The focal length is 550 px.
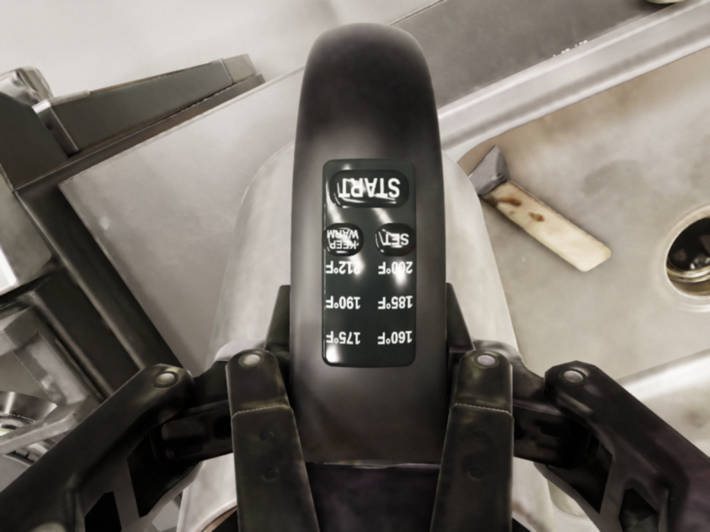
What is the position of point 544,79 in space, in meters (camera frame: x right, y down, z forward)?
(0.116, -0.115, 0.338)

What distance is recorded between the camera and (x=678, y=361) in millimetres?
576

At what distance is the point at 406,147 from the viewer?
13.5cm

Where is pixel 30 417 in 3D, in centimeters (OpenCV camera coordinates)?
(-23.0, 10.8, 39.2)

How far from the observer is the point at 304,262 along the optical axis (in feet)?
0.432

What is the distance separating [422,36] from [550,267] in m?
0.287

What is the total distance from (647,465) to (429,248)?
0.204ft

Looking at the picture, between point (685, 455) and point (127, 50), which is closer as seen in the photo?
point (685, 455)

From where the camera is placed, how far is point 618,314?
1.836 ft

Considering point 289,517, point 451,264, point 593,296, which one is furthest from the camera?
point 593,296

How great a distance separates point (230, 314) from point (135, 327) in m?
0.211

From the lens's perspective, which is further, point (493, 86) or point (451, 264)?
point (493, 86)

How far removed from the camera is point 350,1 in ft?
3.628

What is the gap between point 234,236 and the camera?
0.288m

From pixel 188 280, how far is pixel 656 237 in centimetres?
43.1

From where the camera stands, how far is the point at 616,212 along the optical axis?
1.692 ft

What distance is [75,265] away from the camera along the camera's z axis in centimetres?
35.8
